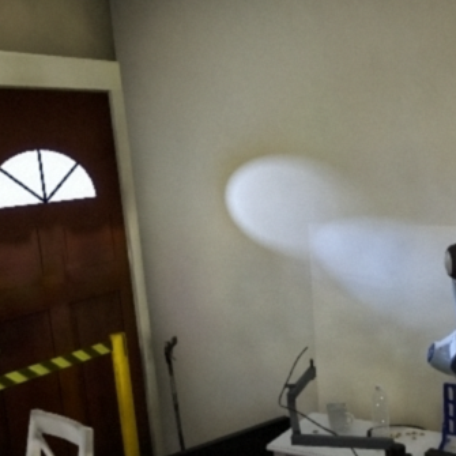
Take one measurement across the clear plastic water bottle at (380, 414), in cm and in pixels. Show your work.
Actual size: about 17.7 cm
Endpoints: (380, 389), (380, 433)
Apparent size = 433 - 389 = 44 px
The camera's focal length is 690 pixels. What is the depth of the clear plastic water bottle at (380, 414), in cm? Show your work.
Distance = focal length * actual size / apparent size = 690 * 17.7 / 44 = 277.6 cm
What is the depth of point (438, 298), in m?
2.65
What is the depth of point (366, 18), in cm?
255.1
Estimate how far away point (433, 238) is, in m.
2.60
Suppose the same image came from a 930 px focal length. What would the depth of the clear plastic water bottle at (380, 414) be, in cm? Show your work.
Distance = focal length * actual size / apparent size = 930 * 17.7 / 44 = 374.1 cm
